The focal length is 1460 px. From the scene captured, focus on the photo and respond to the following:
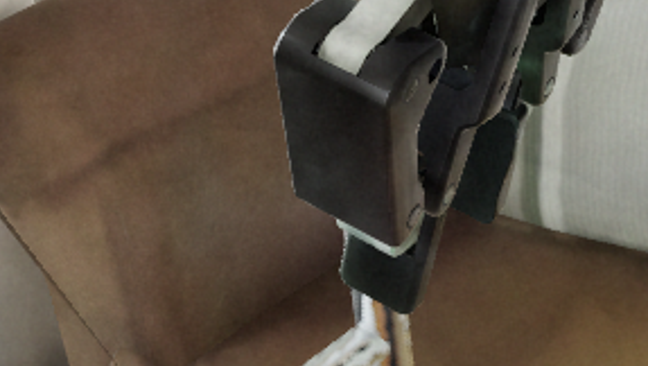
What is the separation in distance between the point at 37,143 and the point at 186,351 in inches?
9.09

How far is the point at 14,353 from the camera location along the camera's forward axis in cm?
180.5

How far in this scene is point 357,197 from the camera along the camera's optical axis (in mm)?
307

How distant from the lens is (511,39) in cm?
30.9

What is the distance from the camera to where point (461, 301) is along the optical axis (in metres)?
1.40

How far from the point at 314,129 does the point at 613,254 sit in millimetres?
1182

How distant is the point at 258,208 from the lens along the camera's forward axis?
4.480 feet

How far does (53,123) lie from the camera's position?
1.29 m

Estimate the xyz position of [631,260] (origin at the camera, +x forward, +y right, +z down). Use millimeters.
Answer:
(1422, 302, 77)

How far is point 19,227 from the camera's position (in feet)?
4.61

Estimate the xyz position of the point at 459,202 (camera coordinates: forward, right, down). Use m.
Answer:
(0.398, 0.037, 0.005)

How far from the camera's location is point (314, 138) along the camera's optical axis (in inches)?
11.72

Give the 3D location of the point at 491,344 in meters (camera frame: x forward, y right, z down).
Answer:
(1.334, 0.153, 0.147)

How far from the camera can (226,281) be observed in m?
1.36
